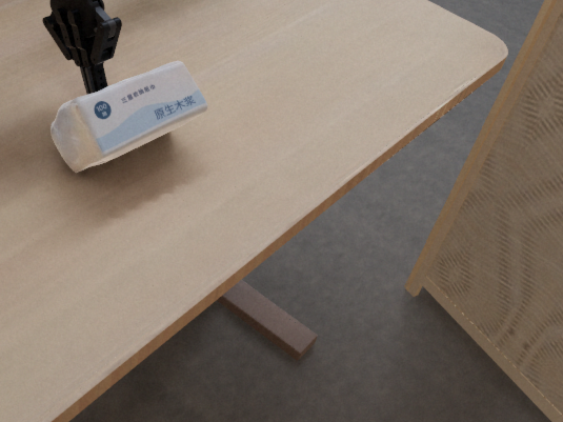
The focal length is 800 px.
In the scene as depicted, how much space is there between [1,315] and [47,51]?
444 millimetres

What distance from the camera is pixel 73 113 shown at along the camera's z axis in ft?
2.748

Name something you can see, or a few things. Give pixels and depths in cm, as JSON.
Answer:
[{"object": "white tissue packet", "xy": [98, 134], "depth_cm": 83.7}]

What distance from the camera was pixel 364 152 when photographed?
1044mm

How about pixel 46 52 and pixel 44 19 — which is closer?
pixel 44 19

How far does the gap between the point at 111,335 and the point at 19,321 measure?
0.089 m

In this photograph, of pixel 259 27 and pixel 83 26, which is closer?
pixel 83 26

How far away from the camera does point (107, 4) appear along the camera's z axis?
3.838ft

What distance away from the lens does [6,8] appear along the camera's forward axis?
1.112 metres

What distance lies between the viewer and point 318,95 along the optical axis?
1.113 metres

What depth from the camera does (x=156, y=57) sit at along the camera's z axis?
1101mm

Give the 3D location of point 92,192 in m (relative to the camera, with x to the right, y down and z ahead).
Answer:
(-0.215, -0.022, 0.894)

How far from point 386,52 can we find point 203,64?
296mm

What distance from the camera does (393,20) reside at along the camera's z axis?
1300mm

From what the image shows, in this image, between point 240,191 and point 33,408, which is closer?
point 33,408

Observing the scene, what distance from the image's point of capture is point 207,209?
2.990ft

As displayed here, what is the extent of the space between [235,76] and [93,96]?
0.307 meters

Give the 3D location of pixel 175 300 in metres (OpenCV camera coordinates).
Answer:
(-0.109, 0.092, 0.810)
